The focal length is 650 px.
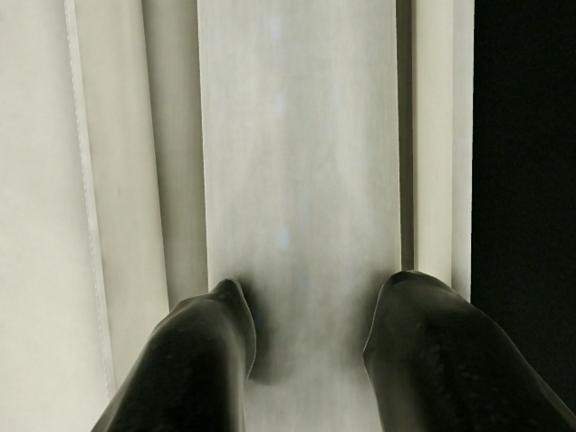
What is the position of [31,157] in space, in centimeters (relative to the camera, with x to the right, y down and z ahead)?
(-5.2, -1.2, 13.2)

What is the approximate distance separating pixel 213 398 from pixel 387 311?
3.3 centimetres

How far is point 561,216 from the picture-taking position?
0.135 m

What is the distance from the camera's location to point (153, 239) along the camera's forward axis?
0.127 metres

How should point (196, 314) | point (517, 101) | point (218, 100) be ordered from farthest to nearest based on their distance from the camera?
1. point (517, 101)
2. point (218, 100)
3. point (196, 314)

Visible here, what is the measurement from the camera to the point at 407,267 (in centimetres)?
13.4

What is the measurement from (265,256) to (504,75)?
66 millimetres

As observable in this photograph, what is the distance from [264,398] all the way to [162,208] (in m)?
0.049

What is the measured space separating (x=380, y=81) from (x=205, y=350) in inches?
2.01

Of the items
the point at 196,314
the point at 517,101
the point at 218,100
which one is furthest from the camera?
the point at 517,101

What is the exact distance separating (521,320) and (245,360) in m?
0.073

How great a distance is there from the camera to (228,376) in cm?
7.1

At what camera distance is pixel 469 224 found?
0.095 m

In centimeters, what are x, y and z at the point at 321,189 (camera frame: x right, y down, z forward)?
(0.5, -0.4, 9.6)

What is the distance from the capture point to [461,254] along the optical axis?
0.315 ft

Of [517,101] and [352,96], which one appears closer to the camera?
[352,96]

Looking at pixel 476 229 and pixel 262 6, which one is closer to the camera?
pixel 262 6

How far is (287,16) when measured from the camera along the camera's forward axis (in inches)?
3.66

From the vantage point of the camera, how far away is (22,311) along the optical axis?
137mm

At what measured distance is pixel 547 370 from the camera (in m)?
0.141

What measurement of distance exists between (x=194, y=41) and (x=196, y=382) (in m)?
0.080

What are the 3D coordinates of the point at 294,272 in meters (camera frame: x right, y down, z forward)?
(0.001, 0.009, 0.098)
